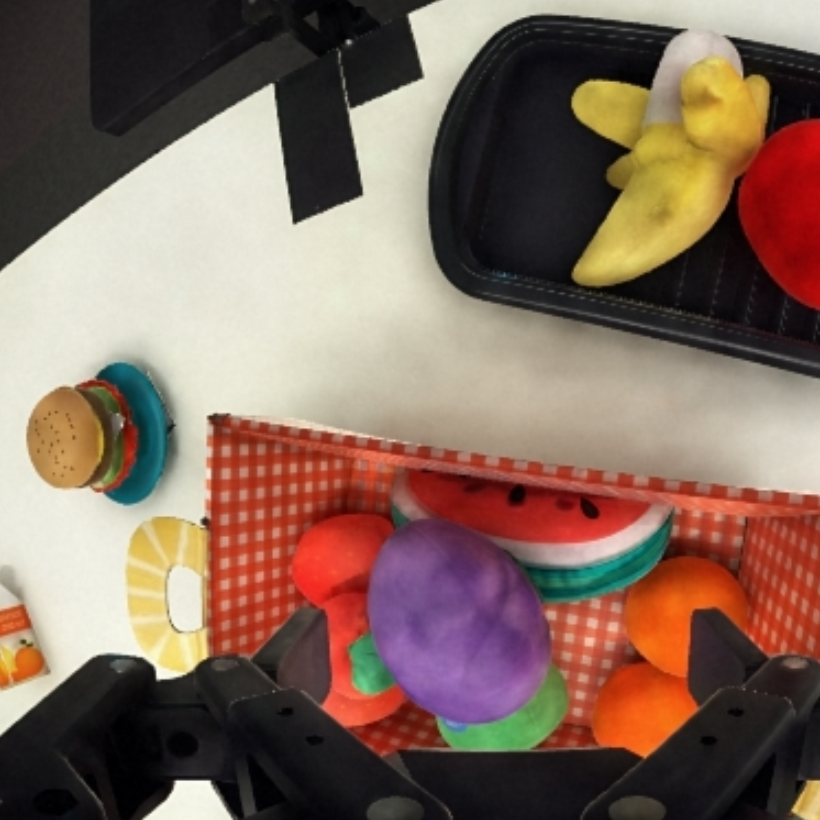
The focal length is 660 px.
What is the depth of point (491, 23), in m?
0.337
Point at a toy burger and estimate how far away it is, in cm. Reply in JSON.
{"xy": [84, 427], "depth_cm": 35.3}
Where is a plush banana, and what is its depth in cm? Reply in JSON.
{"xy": [691, 86], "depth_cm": 21.9}
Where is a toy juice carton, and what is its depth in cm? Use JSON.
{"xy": [16, 640], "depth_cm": 43.7}
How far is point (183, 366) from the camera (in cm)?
39.7
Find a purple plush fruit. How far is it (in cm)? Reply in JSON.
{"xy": [453, 647], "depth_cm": 21.7}
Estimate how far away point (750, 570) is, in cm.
27.6
